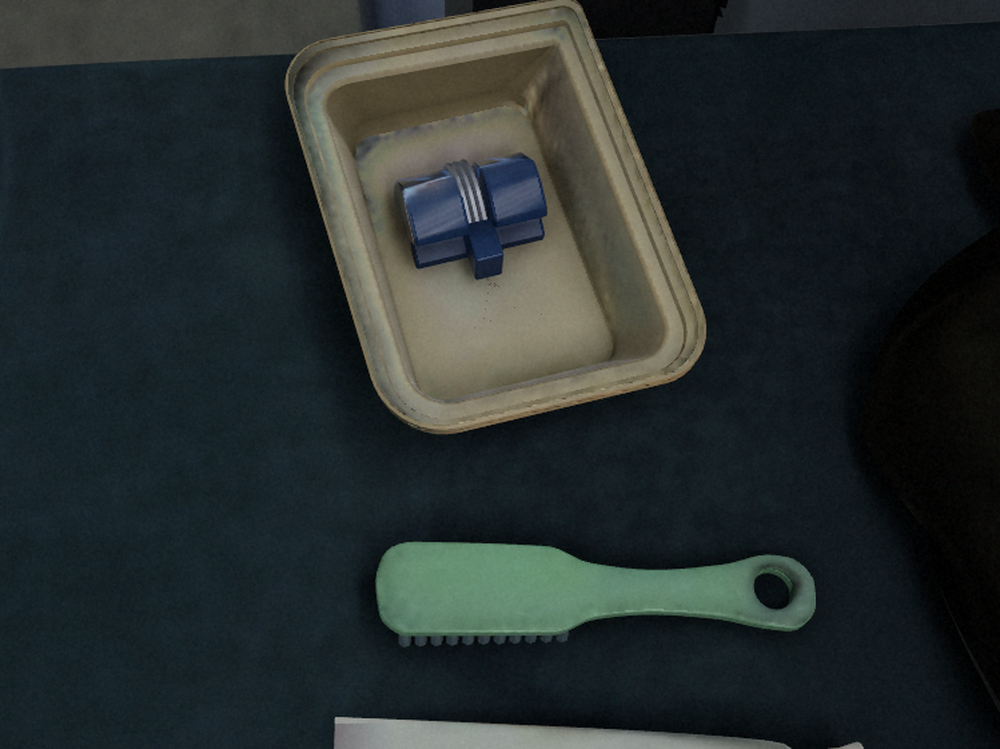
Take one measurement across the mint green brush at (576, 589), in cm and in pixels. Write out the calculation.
Actual size: about 16.6 cm
Edges: (376, 595), (814, 583)
Apparent size = sqrt((814 - 376)^2 + (595 - 583)^2) = 438 px
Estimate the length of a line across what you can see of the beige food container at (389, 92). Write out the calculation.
Actual size: about 13.1 cm
Edges: (335, 259), (644, 166)
Apparent size = sqrt((644 - 335)^2 + (259 - 166)^2) = 323 px
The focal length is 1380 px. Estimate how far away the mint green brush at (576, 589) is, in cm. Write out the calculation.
Depth = focal length * actual size / apparent size = 1380 * 16.6 / 438 = 52.3 cm
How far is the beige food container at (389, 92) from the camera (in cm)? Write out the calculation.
Depth = focal length * actual size / apparent size = 1380 * 13.1 / 323 = 56.0 cm
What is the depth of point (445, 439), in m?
0.545
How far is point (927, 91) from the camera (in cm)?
63.7
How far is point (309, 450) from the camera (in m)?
0.540
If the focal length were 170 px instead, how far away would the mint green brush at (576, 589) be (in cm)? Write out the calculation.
Depth = focal length * actual size / apparent size = 170 * 16.6 / 438 = 6.4 cm
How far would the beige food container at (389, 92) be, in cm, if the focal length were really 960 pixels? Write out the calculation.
Depth = focal length * actual size / apparent size = 960 * 13.1 / 323 = 38.9 cm
